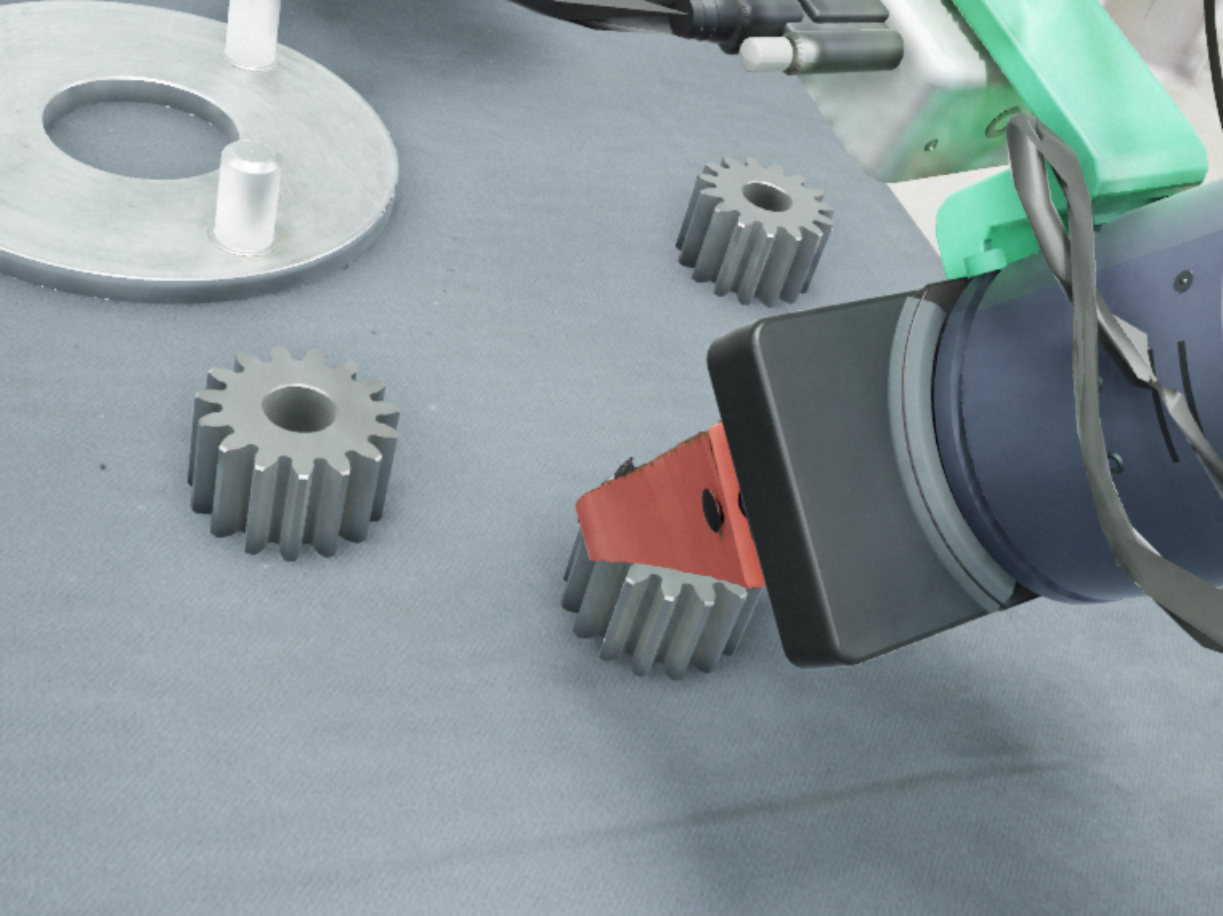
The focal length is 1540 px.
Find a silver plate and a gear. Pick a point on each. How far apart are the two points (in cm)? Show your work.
Silver plate: pixel (280, 217), depth ≈ 40.5 cm
Gear: pixel (779, 243), depth ≈ 44.4 cm
Offset across the image ≈ 13.3 cm
Depth offset = 44.4 - 40.5 = 3.9 cm
Total distance = sqrt(offset across the image^2 + depth offset^2) = sqrt(13.3^2 + 3.9^2) = 13.9 cm
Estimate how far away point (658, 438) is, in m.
0.395
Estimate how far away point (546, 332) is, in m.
0.414
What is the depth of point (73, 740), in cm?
28.2
